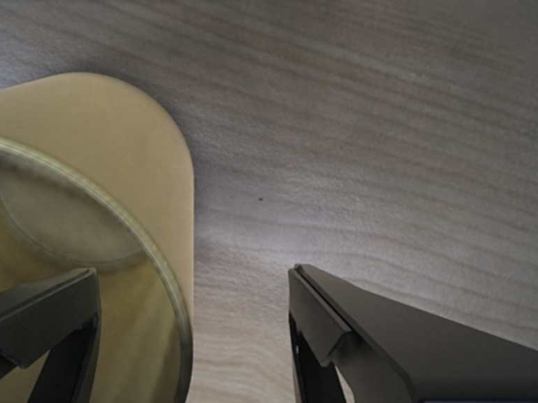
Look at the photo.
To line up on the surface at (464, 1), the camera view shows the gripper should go up.
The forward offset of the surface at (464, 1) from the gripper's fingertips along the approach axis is 75mm.
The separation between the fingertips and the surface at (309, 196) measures 82mm.
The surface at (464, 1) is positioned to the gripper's right.
